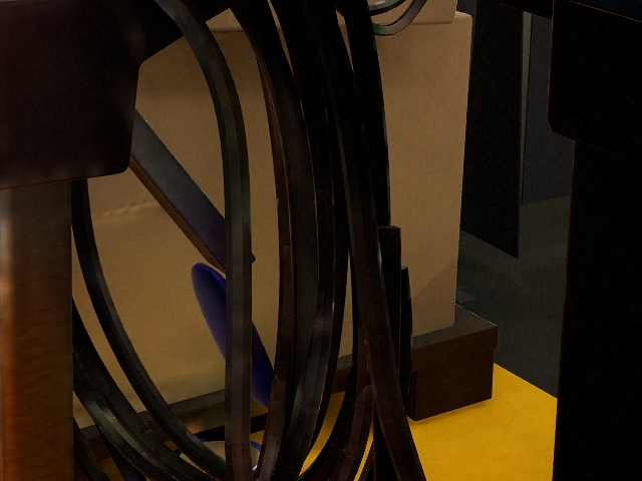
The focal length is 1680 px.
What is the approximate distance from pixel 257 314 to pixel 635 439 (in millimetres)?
1226

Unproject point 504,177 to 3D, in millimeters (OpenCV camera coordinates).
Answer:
(225, -77, 2073)

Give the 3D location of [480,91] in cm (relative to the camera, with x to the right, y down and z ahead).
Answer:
(19.8, -18.4, 207.9)

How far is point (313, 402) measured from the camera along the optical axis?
354 millimetres

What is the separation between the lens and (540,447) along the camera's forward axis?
1668 mm

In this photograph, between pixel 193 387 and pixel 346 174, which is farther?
pixel 193 387

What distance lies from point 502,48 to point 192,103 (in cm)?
66.2

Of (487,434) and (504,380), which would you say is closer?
(487,434)

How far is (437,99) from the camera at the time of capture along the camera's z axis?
63.17 inches

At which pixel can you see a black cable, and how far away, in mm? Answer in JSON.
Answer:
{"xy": [368, 243], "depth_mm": 338}

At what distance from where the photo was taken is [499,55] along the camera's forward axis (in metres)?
2.03

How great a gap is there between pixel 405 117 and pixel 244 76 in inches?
7.40

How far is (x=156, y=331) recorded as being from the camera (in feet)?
4.98

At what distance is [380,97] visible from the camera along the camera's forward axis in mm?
365

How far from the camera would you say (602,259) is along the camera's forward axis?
1.165 feet

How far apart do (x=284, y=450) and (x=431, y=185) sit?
1.29 metres

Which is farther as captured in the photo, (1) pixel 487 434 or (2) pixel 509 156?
(2) pixel 509 156

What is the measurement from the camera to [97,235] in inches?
57.14
